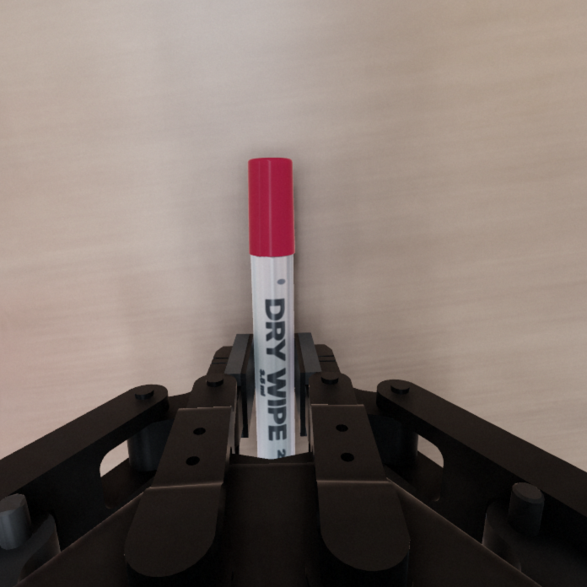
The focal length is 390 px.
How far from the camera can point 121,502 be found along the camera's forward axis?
3.70 inches

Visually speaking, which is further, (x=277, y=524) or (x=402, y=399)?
(x=402, y=399)

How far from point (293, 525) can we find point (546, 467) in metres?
0.051

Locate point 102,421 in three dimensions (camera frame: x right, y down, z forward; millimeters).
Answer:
(-45, 30, 92)

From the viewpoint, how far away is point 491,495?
8.1 centimetres

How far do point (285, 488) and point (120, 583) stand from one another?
0.097 feet

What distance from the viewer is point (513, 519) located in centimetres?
7.3

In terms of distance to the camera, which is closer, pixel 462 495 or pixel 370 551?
pixel 370 551

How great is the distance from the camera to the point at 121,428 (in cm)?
9.1

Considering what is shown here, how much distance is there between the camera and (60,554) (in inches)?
2.41

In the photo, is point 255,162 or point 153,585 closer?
point 153,585

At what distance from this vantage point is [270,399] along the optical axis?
14.8 centimetres

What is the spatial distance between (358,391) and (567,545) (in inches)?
2.19

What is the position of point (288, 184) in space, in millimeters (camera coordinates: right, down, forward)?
(-2, -37, 130)

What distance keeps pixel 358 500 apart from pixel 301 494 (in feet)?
0.052

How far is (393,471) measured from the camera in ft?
0.344

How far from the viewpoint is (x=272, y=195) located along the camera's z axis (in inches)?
5.06
